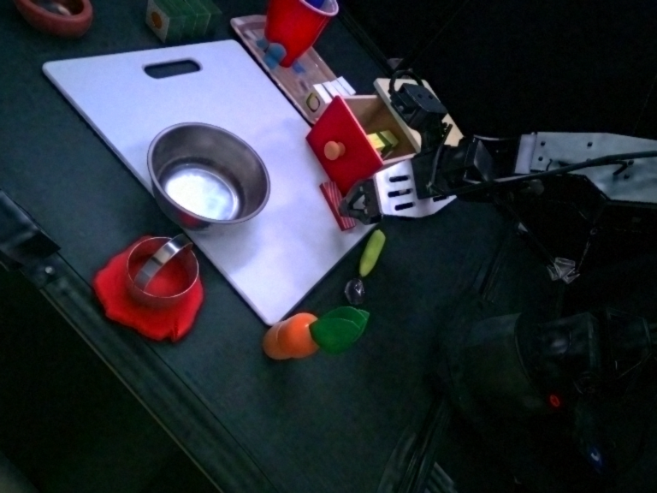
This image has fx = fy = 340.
Q: Which one is closer to the lens, the tray located at (313, 63) or the carrot located at (336, 336), in this image?
A: The carrot.
Q: Which one is closer to the lens, the small metal biscuit cutter located at (168, 246) or pixel (467, 28), in this image?
A: The small metal biscuit cutter located at (168, 246).
Q: Which one is closer to the lens, the metal bowl located at (197, 182) or the red cup located at (290, 36), in this image?
A: The metal bowl.
Q: Which one is closer to the lens, pixel (622, 34) or pixel (471, 137), in this image?
A: Pixel (471, 137).
Q: Which one is closer to the lens, pixel (589, 266) or pixel (482, 348), in this image?
A: Pixel (482, 348).
Q: Which one is closer to the lens, pixel (381, 21) or pixel (86, 79), in this image?
A: Pixel (86, 79).
